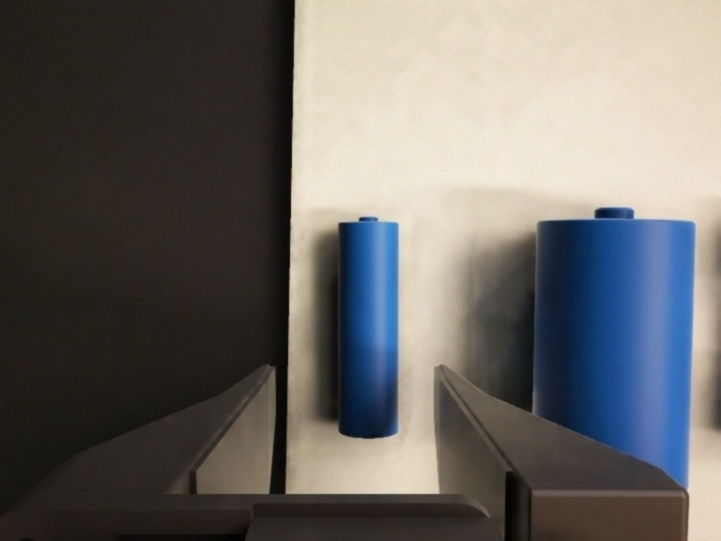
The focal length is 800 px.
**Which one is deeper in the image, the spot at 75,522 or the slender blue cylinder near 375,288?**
the slender blue cylinder near 375,288

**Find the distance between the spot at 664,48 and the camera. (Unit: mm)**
approximately 192 millimetres

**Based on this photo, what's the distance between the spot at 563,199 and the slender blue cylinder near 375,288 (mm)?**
approximately 52 millimetres

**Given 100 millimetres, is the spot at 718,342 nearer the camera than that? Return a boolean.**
false

